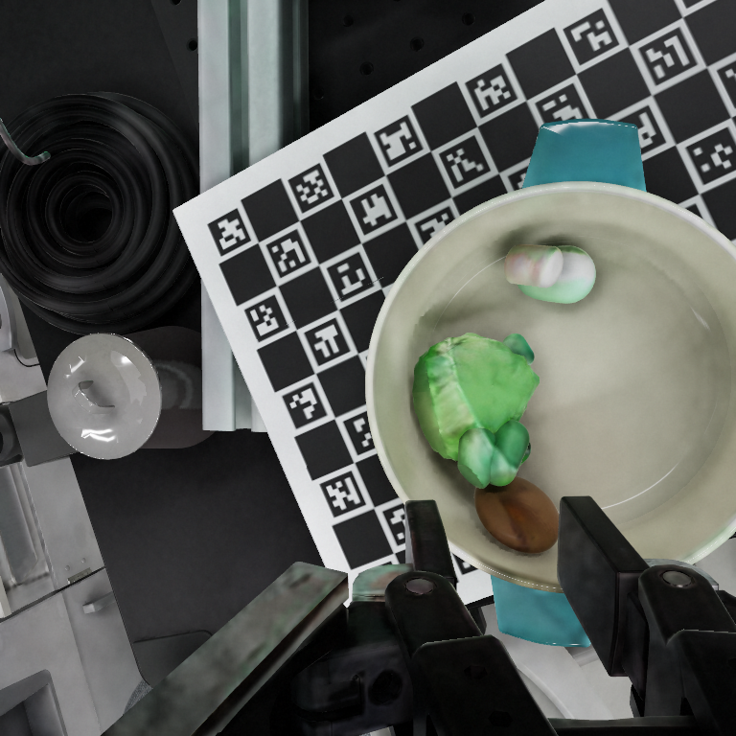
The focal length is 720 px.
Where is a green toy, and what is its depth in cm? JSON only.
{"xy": [455, 383], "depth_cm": 25.0}
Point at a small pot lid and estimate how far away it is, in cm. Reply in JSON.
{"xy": [123, 391], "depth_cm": 30.9}
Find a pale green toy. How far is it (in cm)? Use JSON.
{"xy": [548, 269], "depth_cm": 24.3}
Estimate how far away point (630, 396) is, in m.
0.27
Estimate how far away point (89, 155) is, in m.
0.36
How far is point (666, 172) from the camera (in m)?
0.26
